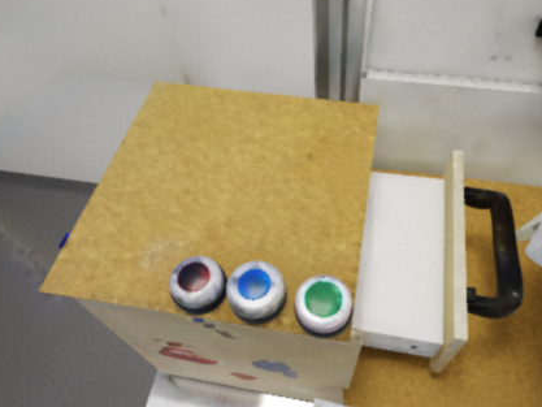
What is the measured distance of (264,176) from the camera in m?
0.635

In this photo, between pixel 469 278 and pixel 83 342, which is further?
pixel 83 342

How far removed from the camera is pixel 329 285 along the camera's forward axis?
480 mm

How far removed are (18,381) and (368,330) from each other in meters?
1.734

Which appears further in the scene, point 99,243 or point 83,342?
point 83,342

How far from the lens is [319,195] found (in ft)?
1.977

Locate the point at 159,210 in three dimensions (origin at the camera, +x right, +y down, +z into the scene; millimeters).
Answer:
(-162, 10, 619)

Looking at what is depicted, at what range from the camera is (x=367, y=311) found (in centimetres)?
61.1

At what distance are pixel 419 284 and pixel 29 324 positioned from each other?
1857mm

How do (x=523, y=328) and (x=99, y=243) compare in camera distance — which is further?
(x=523, y=328)

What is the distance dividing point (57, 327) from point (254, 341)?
5.373 feet

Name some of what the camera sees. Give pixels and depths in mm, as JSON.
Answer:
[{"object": "green button", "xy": [341, 324], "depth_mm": 463}, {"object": "drawer", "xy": [389, 302], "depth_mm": 615}, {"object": "blue button", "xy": [254, 311], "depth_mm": 474}, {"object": "dark red button", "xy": [195, 278], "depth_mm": 503}]

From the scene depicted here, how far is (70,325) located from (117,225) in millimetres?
1504

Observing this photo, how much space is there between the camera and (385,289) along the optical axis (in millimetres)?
628

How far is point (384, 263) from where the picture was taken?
2.146ft

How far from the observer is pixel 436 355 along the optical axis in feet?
1.985

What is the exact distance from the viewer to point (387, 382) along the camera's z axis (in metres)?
0.664

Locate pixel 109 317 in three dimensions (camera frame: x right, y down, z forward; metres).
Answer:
(-0.230, 0.164, 0.608)
